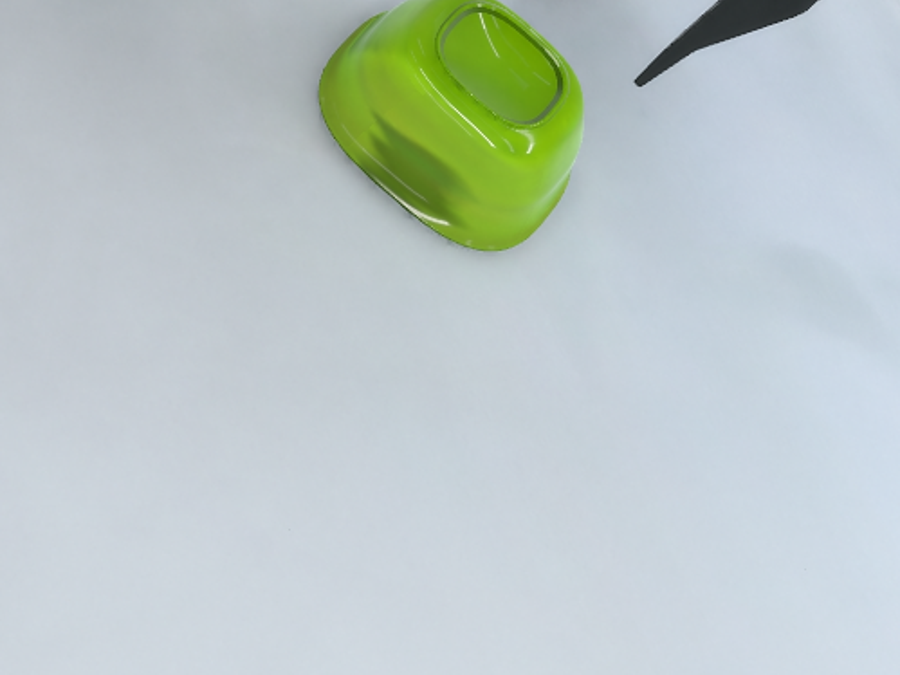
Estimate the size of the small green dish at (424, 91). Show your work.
True size ≈ 9.4 cm
Edges: (362, 25), (560, 198)
Size in pixels = √((560 - 362)² + (198 - 25)²) = 263 px
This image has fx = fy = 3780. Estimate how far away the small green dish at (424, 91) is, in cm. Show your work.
Distance = focal length × true size / size in pixels = 3780 × 9.4 / 263 = 135.1 cm
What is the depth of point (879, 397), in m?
1.411
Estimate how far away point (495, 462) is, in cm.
128.0
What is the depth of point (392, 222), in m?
1.321
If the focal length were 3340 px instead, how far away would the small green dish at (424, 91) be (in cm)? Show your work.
Distance = focal length × true size / size in pixels = 3340 × 9.4 / 263 = 119.4 cm
